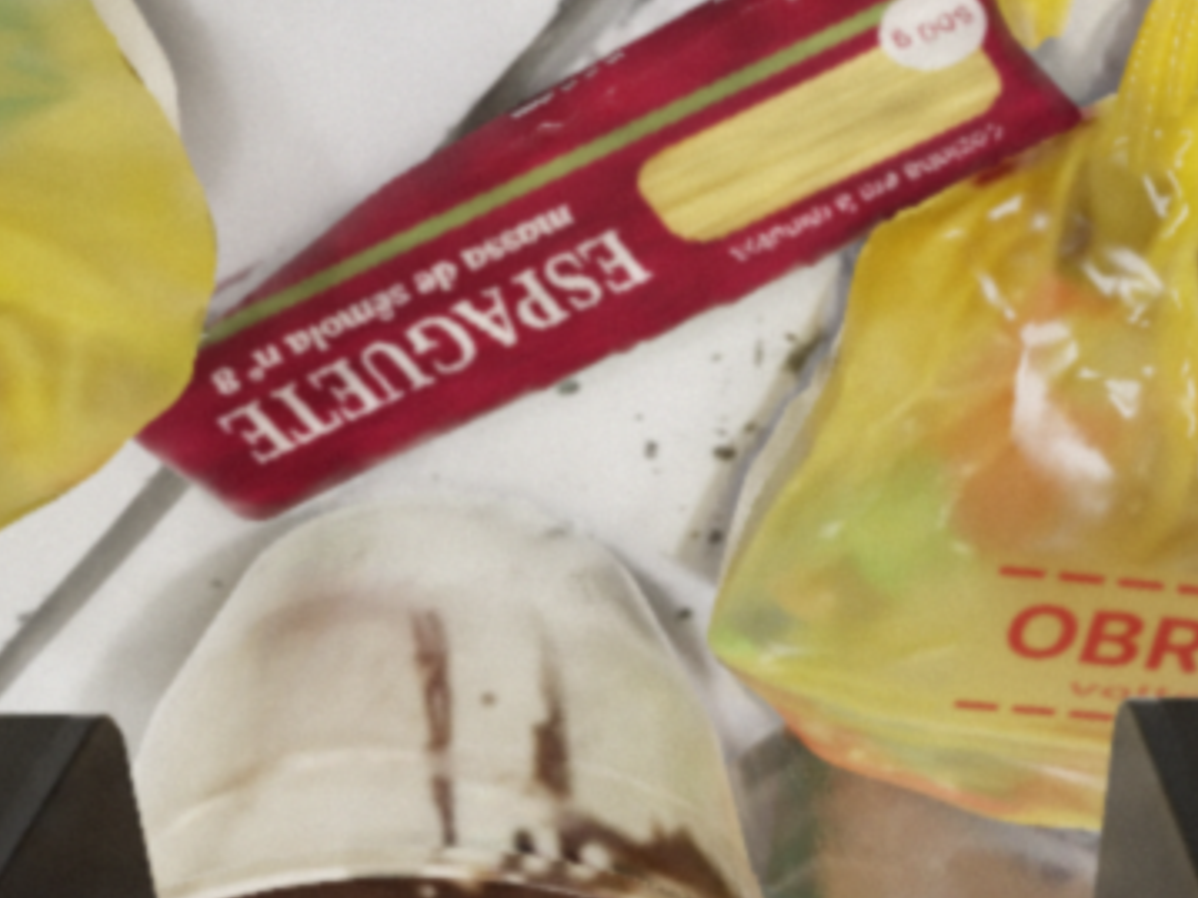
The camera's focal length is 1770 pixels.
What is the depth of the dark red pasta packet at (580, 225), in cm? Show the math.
Actual size ≈ 25.6 cm
Edges: (148, 453), (997, 7)
Size in pixels = √((997 - 148)² + (453 - 7)²) = 959 px
Depth = focal length · actual size / size in pixels = 1770 · 25.6 / 959 = 47.2 cm
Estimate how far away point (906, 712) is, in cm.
53.0
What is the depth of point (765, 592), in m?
0.51
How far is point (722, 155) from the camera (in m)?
0.44
